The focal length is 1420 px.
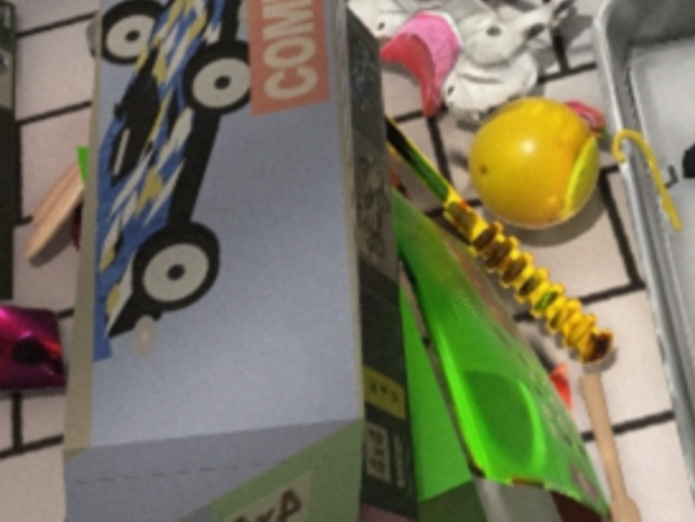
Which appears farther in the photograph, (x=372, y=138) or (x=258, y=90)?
(x=372, y=138)

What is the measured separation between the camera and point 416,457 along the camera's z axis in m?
0.501

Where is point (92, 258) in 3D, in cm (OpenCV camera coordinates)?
(-8.6, -0.1, 48.5)

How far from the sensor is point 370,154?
1.865ft

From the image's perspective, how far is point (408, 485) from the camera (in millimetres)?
483

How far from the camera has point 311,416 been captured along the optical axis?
0.421 m

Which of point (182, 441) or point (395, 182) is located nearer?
point (182, 441)

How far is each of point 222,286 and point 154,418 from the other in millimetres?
51

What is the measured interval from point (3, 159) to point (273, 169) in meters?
0.342

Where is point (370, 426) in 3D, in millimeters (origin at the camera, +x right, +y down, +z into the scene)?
(8, 56, 477)

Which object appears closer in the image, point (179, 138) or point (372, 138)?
point (179, 138)

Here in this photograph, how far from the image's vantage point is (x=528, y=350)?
1.962ft

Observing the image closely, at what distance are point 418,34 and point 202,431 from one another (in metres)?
0.362

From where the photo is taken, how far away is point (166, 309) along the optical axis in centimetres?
46.2

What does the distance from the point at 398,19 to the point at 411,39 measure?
0.021m

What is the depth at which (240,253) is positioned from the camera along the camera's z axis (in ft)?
1.537

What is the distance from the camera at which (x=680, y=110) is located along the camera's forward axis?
27.94 inches
